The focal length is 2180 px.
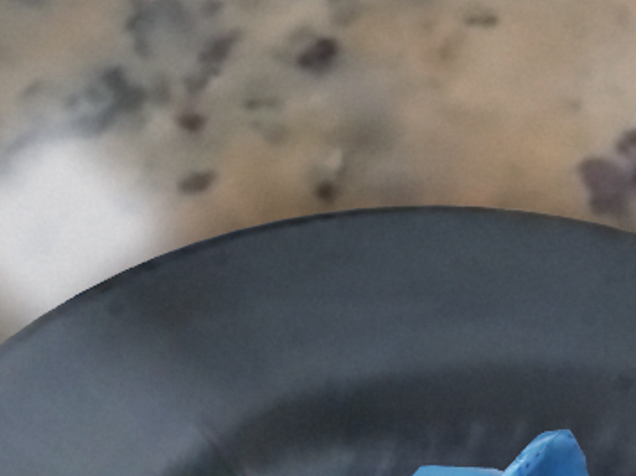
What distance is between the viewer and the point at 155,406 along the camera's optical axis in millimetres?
327

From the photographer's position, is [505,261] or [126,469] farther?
[505,261]

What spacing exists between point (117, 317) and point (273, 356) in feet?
0.081

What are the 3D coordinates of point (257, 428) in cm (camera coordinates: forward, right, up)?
(33.0, -0.9, -2.9)

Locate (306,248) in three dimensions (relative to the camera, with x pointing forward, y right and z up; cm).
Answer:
(34.1, -0.2, -0.2)

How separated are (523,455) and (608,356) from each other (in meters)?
0.045

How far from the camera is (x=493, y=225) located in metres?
0.347

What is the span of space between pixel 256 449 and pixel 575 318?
55 millimetres

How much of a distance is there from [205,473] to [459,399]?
4.1 centimetres

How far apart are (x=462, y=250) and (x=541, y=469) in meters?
0.056

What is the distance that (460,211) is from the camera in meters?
0.348

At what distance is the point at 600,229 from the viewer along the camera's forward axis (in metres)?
0.349

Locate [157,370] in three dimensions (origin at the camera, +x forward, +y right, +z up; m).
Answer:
(0.329, -0.024, -0.020)

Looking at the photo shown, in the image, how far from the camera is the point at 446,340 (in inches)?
13.34

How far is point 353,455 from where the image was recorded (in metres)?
0.334

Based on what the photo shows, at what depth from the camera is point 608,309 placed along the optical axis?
0.342 m

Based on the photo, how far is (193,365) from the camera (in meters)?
0.330

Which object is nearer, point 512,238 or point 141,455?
point 141,455

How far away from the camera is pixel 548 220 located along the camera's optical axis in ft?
1.143

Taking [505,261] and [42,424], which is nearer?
[42,424]

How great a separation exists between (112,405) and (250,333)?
0.024 m
